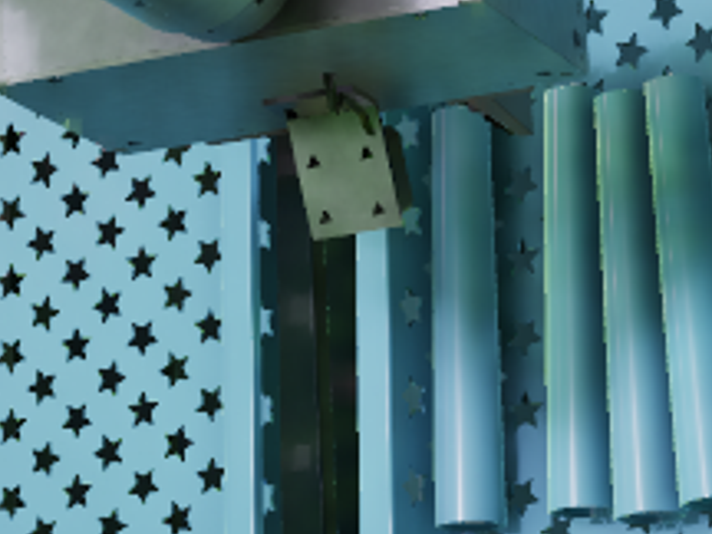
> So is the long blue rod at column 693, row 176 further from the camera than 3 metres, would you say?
nope
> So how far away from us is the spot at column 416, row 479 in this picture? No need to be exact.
1.4 metres
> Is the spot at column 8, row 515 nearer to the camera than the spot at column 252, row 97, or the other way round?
the spot at column 252, row 97
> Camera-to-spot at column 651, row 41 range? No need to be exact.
1.4 metres
